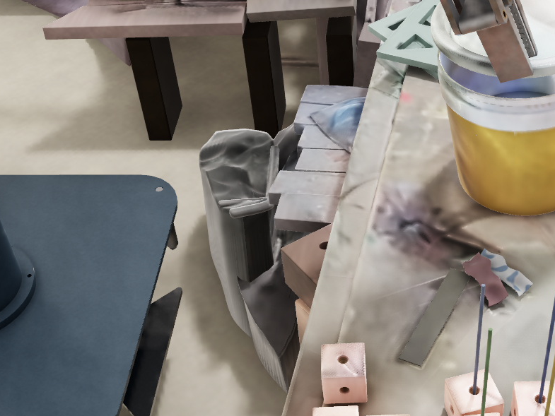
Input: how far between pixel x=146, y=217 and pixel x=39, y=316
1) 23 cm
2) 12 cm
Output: 1) 23 cm
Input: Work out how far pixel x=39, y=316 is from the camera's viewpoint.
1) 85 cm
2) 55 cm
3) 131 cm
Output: 3) 131 cm
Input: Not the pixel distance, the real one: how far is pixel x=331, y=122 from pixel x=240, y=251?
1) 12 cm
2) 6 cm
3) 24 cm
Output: 3) 24 cm
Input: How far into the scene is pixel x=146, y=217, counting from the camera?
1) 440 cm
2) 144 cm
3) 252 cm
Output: 2) 144 cm
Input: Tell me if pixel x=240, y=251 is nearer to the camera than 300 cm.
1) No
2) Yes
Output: 2) Yes
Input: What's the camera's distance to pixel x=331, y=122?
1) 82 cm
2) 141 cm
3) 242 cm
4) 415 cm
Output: 2) 141 cm
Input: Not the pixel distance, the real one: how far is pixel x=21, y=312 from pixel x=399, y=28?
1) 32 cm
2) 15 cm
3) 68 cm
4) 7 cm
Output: 3) 68 cm
